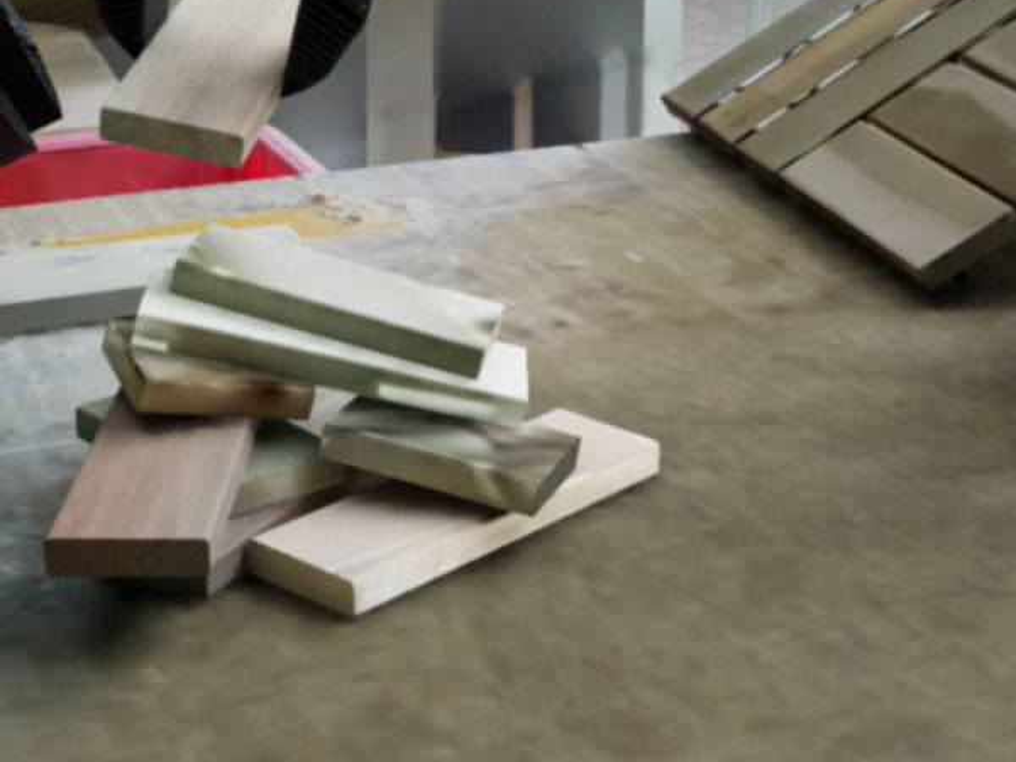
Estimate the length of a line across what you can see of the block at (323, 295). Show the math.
Physical size ~ 10.7 cm
Endpoints: (181, 255), (493, 343)
Size in pixels = sqrt((493 - 181)**2 + (343 - 255)**2) = 324 px
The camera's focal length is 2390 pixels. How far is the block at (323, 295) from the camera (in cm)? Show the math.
Depth = focal length * physical size / size in pixels = 2390 * 10.7 / 324 = 78.9 cm
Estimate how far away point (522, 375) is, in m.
0.810
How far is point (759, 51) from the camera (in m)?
1.242
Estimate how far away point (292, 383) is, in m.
0.783
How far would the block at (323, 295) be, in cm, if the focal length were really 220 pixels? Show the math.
Depth = focal length * physical size / size in pixels = 220 * 10.7 / 324 = 7.3 cm
